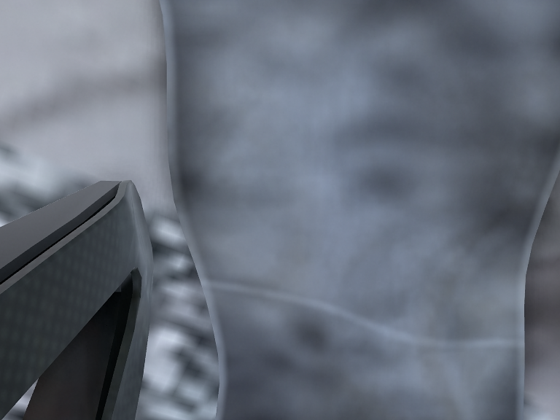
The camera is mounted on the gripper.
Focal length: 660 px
Measure how far the spot at pixel x=424, y=204 is from the gripper's fingertips. Tell me briefly.
Something like 9 mm.
The spot at pixel x=186, y=4 is on the left or the right of the end effector? Tell me briefly.
Easy: left.
Determine whether the spot at pixel x=246, y=348 is within 90 mm of the end-effector fingertips.
yes
Ignoring left-right and up-down, how far ahead of the fingers along the gripper's axis is the spot at pixel x=186, y=4? Tell me briefly.
10 mm or so.
